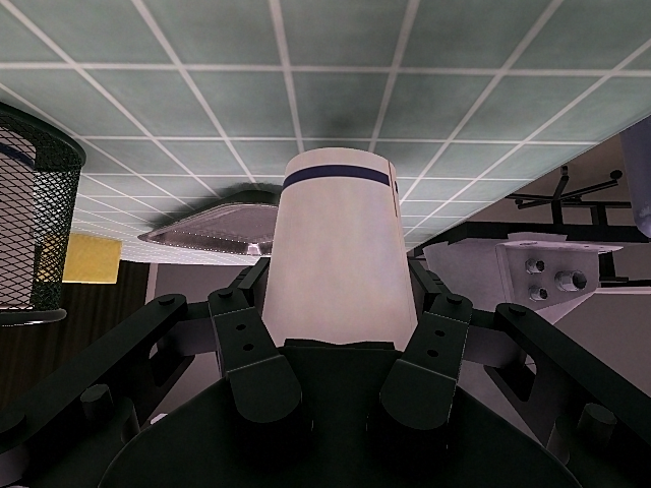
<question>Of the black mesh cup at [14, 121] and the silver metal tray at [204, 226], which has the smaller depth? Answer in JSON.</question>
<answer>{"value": "black mesh cup"}</answer>
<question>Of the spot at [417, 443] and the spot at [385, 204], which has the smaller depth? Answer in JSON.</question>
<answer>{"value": "spot at [417, 443]"}</answer>
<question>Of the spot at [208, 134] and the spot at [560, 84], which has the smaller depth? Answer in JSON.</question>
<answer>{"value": "spot at [560, 84]"}</answer>
